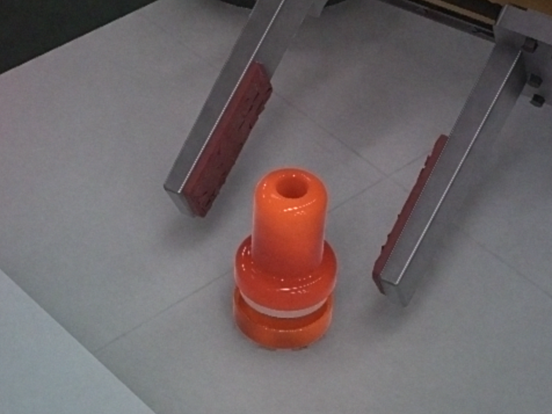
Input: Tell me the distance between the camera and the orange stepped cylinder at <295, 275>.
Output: That's 42.7 centimeters.
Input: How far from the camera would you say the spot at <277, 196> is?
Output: 41.6 centimeters from the camera.
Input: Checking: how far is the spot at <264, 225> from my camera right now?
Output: It's roughly 41.9 centimeters from the lens.
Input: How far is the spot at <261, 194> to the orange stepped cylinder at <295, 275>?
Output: ~2.3 centimeters
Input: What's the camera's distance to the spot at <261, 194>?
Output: About 41.8 centimeters.
